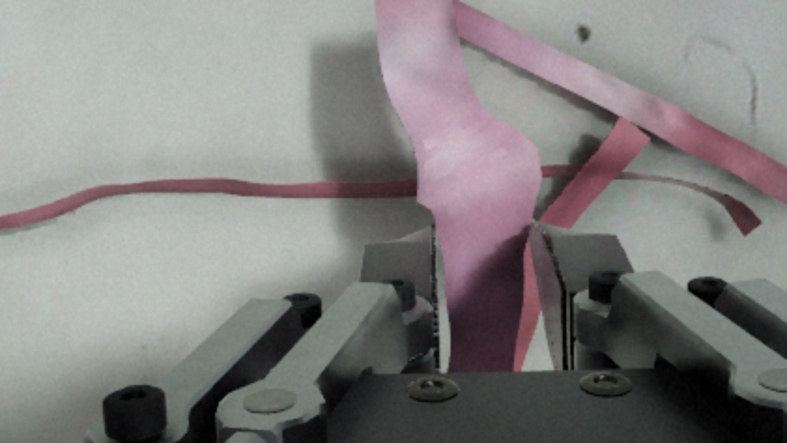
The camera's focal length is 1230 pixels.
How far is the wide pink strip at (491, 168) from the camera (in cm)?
22.8
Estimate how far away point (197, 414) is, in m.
0.126
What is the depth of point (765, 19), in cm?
27.0
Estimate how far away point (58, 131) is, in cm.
27.5
